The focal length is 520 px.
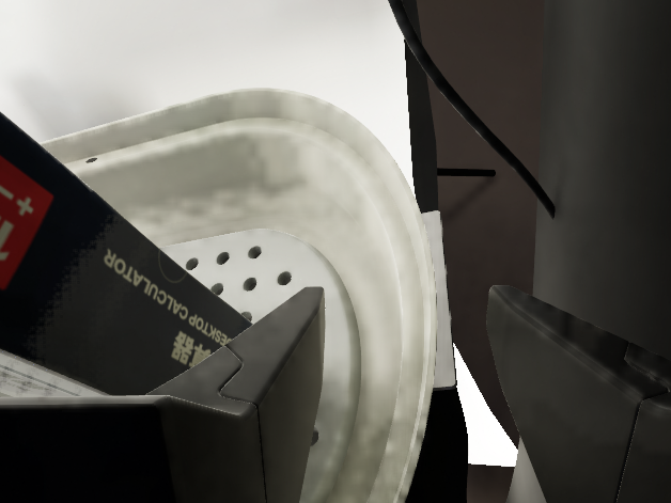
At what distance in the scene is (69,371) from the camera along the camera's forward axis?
10.8 centimetres

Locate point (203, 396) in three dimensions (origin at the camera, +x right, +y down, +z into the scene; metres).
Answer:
(-0.016, 0.017, 0.063)

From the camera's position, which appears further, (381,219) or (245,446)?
(381,219)

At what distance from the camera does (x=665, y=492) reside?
5.6 centimetres

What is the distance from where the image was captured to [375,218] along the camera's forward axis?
6.98 inches

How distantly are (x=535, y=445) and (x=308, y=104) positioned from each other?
14.7 centimetres

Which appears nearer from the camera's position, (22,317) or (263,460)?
(263,460)

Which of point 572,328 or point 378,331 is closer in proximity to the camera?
point 572,328

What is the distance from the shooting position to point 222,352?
7.6 cm

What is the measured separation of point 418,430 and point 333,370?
69 millimetres

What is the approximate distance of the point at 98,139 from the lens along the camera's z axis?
239mm

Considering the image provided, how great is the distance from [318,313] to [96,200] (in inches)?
2.30

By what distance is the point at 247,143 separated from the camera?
0.726ft

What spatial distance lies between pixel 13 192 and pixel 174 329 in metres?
0.052

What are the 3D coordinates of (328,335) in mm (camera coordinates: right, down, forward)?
(-2, 31, 190)

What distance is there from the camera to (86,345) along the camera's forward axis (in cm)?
11.2

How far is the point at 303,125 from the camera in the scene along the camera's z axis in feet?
0.667

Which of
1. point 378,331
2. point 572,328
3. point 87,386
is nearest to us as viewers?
point 572,328

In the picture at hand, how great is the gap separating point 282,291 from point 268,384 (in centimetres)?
14.3

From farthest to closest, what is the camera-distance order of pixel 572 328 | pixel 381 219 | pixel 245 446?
pixel 381 219, pixel 572 328, pixel 245 446

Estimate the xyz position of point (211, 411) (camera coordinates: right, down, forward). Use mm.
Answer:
(-11, 14, 48)

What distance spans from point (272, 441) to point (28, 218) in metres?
0.067

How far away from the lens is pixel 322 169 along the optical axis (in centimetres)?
20.5
